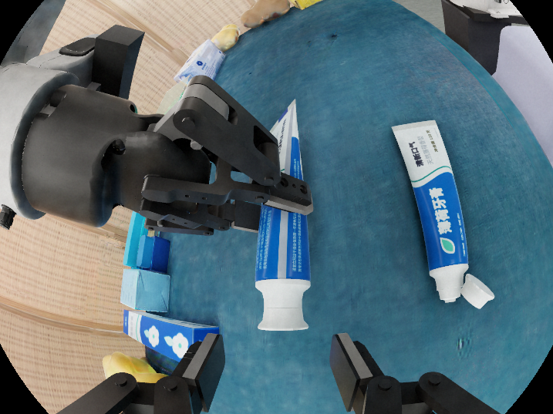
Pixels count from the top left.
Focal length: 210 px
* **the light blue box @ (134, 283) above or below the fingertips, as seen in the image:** above
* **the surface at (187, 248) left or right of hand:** left
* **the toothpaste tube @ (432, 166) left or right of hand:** right
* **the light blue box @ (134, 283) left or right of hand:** left
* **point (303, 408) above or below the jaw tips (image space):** below
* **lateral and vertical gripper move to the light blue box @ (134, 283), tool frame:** left 9.6 inches; down 2.3 inches
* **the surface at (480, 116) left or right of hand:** right
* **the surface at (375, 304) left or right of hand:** right
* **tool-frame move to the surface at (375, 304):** right 3.7 inches; down 0.8 inches; forward 3.4 inches
